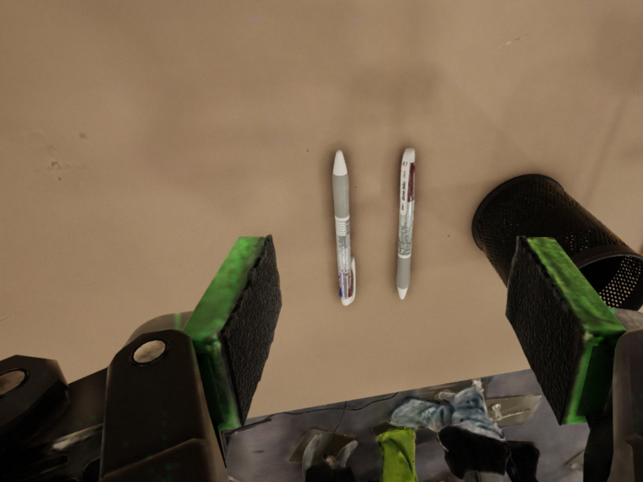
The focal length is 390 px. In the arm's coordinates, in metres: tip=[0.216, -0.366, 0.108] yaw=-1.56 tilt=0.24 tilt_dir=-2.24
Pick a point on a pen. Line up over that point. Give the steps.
Pen: at (344, 258)
Spot straight below the gripper: (336, 94)
Error right in the image ≈ -0.002 m
Error up in the image ≈ -0.124 m
Image right, in the arm's axes = (cos(yaw), sin(yaw)) = (cos(-1.56), sin(-1.56)) = (0.011, -1.000)
Image up, in the arm's axes = (-sin(yaw), cos(yaw)) = (1.000, 0.011)
Move = error right × image right + error up × image up = -0.002 × (0.011, -1.000) + (-0.124) × (1.000, 0.011) = (-0.124, 0.001) m
Target = tip + move = (0.216, -0.366) + (-0.124, 0.001) = (0.092, -0.365) m
Distance to move = √((-0.124)² + 0.001²) = 0.124 m
Lined up already (within 0.02 m)? 0.124 ≥ 0.02, so no
